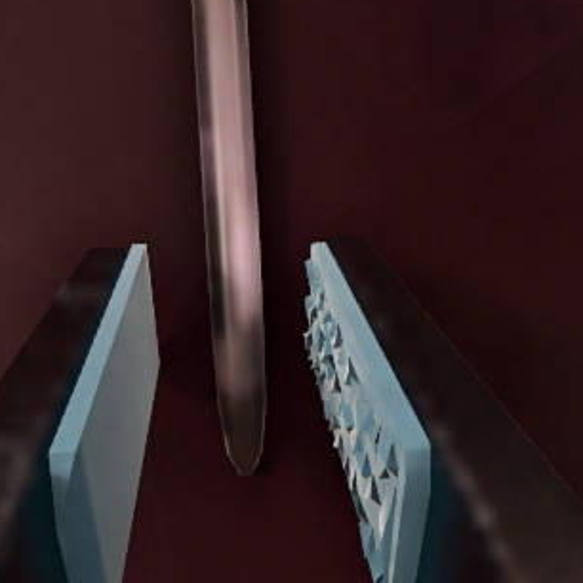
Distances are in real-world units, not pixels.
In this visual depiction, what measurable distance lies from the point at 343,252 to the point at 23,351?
0.148 ft

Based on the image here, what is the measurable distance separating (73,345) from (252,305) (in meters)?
0.044

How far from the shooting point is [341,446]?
70 mm

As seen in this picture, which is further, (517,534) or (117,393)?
(117,393)

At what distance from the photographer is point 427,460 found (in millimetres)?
47

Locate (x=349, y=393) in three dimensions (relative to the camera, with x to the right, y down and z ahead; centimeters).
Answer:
(0.6, 1.1, 6.6)

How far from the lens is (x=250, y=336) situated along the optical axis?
101mm

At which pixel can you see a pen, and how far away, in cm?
(227,231), 10.1 cm

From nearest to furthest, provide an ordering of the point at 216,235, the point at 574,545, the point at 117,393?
the point at 574,545 → the point at 117,393 → the point at 216,235

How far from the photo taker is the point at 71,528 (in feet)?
0.147

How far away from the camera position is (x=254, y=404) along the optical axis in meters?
0.100

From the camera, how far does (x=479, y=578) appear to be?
0.037 metres

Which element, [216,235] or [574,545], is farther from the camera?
[216,235]

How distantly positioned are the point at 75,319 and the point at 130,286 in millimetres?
10

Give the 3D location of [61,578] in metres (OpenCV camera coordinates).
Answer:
(-0.019, 0.023, 0.047)

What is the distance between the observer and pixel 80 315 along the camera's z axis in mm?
68

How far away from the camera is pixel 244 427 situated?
9.9cm

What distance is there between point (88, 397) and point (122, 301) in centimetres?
2.1
